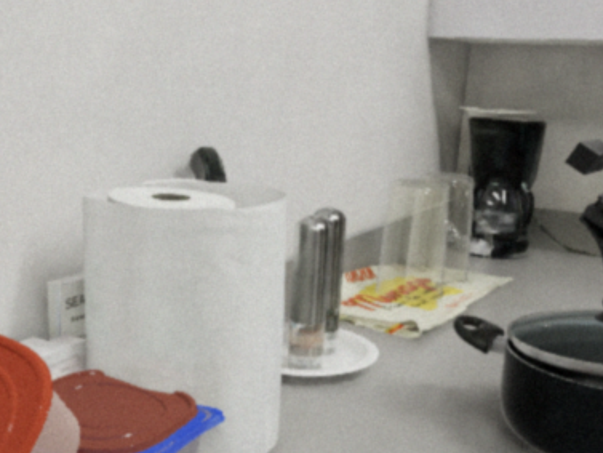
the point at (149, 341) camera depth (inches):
31.4
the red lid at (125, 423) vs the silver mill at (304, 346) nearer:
red lid
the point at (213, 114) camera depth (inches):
44.9
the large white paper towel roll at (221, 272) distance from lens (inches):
30.3
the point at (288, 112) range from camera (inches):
52.4
